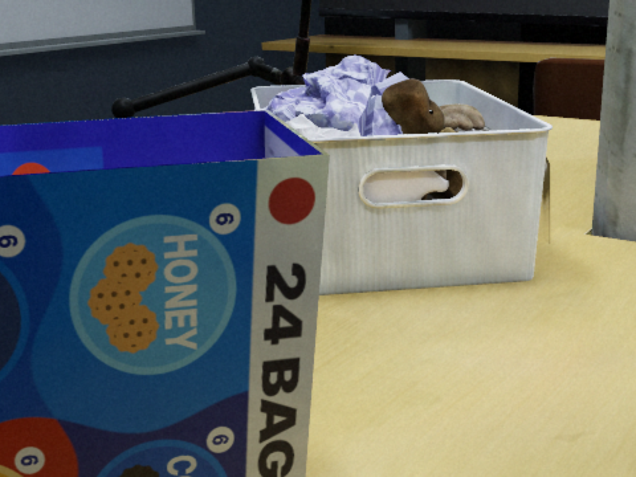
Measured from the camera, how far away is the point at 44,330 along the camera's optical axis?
411 millimetres

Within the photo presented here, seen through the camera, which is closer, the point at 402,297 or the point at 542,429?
the point at 542,429

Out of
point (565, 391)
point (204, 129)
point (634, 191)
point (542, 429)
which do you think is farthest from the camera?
point (634, 191)

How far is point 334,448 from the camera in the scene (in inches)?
23.87

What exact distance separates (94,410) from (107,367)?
2.3 centimetres

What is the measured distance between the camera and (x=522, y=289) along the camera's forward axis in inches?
34.92

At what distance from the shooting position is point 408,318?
2.701 feet

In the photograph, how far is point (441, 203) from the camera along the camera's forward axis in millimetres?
864

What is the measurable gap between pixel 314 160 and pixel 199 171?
2.10 inches

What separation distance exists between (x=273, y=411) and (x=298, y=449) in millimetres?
28

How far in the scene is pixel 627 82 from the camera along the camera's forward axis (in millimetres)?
991

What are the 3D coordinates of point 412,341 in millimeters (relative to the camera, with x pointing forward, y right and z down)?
(774, 84, 91)

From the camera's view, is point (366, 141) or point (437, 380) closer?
point (437, 380)

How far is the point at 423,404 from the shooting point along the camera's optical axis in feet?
2.17

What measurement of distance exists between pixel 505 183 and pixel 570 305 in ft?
0.45

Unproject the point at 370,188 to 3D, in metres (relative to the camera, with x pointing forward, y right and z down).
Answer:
(0.855, 0.051, -0.049)

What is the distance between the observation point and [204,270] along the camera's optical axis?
0.42 m
